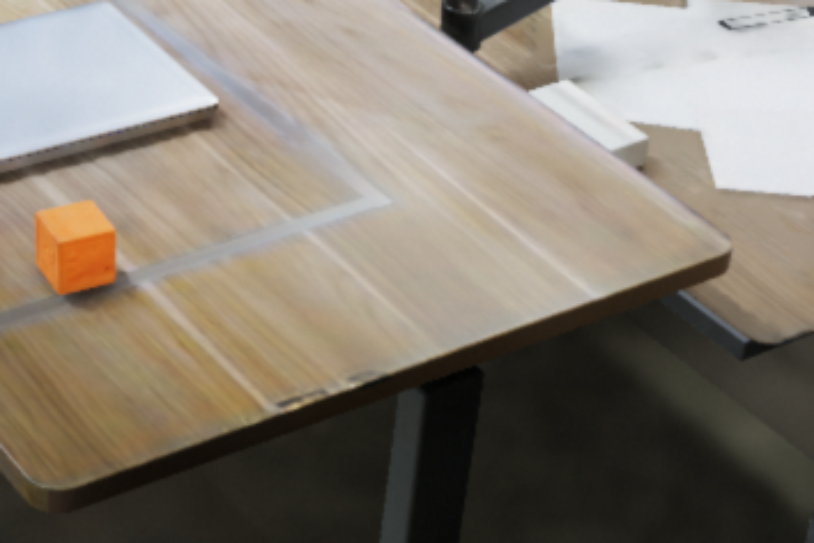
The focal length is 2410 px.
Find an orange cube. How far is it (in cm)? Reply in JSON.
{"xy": [90, 256], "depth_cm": 209.8}
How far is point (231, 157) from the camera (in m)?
2.312
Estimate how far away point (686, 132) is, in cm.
262.4
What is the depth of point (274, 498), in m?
3.259
